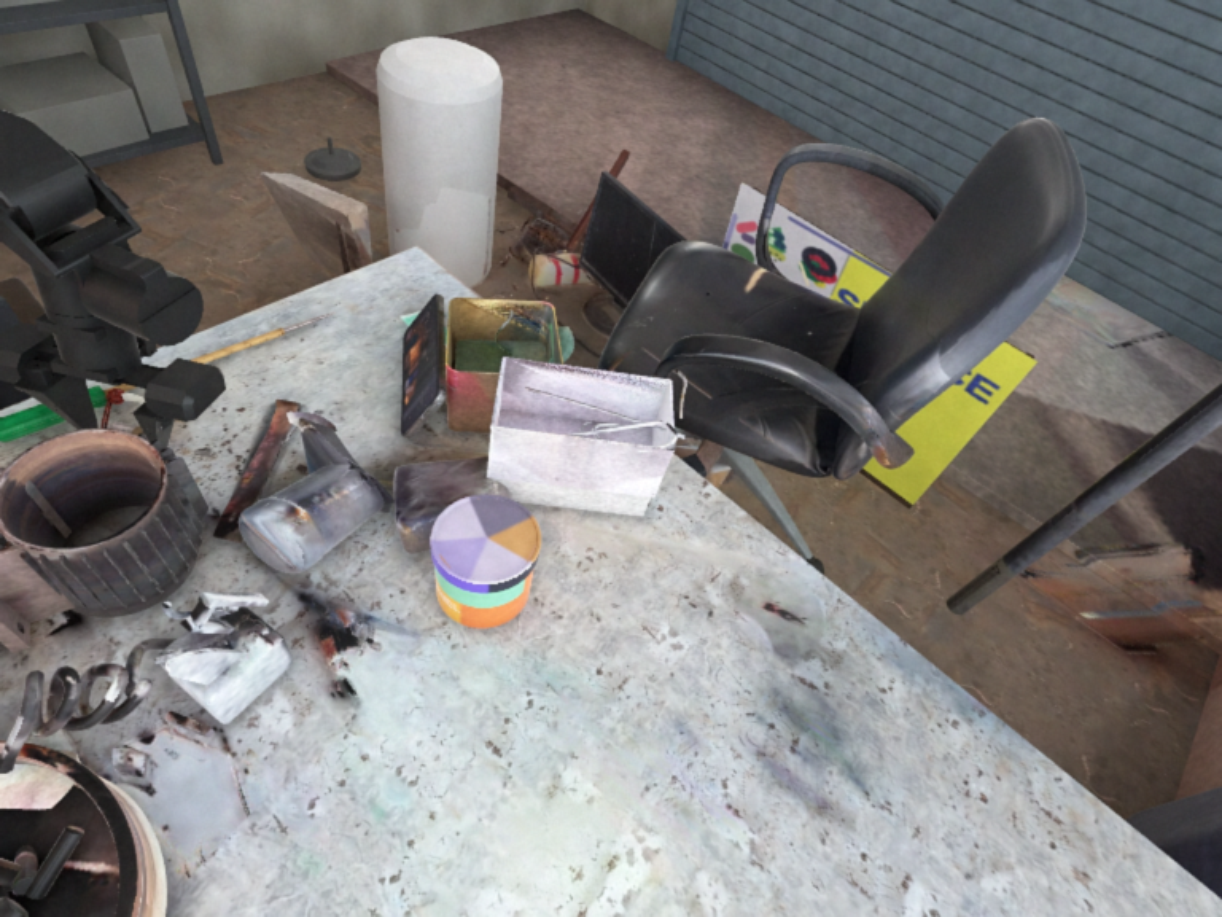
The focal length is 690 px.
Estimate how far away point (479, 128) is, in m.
1.833
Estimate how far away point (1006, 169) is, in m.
1.159
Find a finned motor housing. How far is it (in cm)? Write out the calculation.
Position in the image: (118, 562)
Opposite edges: (59, 434), (118, 615)
Size in pixels = sqrt((118 - 59)^2 + (615 - 434)^2) = 190 px
True size ≈ 16.0 cm
Distance = focal length * true size / size in pixels = 690 * 16.0 / 190 = 58.1 cm
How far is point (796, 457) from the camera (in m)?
1.336
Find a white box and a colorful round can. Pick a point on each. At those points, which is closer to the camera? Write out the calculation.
White box: at (552, 424), depth ≈ 76.0 cm
Colorful round can: at (454, 605), depth ≈ 62.2 cm
Compare the depths: 62.2 < 76.0
Closer: colorful round can
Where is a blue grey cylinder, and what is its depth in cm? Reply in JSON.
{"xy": [317, 497], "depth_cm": 61.7}
